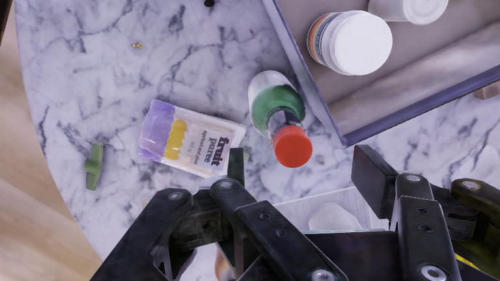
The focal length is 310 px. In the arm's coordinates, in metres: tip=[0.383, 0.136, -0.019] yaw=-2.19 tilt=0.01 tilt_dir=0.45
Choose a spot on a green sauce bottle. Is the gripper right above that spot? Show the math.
Green sauce bottle: pixel (268, 98)
Going straight down, the gripper lands at: (290, 146)
Gap right in the picture ≈ -0.007 m
Gap up in the picture ≈ 0.012 m
Picture right, in the arm's axes = (cos(yaw), sin(yaw)) = (cos(-2.19), sin(-2.19)) = (-0.580, -0.814)
Picture up, in the arm's axes = (-sin(yaw), cos(yaw)) = (0.814, -0.580)
Move = gap right × picture right + gap up × picture up = -0.007 × (-0.580, -0.814) + 0.012 × (0.814, -0.580) = (0.014, -0.001) m
Goal = tip + move = (0.383, 0.136) + (0.014, -0.001) = (0.397, 0.135) m
Length of the move = √(0.014² + (-0.001)²) = 0.014 m
Lined up (within 0.02 m)? 0.014 < 0.02, so yes
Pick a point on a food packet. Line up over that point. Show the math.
Food packet: pixel (165, 131)
Going straight down, the gripper lands at: (290, 146)
Gap right in the picture ≈ -0.113 m
Gap up in the picture ≈ -0.040 m (as if seen from straight overhead; perspective puts the point's pixel above the landing spot)
Picture right, in the arm's axes = (cos(yaw), sin(yaw)) = (cos(-2.19), sin(-2.19)) = (-0.580, -0.814)
Picture up, in the arm's axes = (-sin(yaw), cos(yaw)) = (0.814, -0.580)
Move = gap right × picture right + gap up × picture up = -0.113 × (-0.580, -0.814) + (-0.040) × (0.814, -0.580) = (0.033, 0.115) m
Goal = tip + move = (0.383, 0.136) + (0.033, 0.115) = (0.416, 0.251) m
Length of the move = √(0.033² + 0.115²) = 0.120 m
Already lined up (within 0.02 m)? 0.120 ≥ 0.02, so no
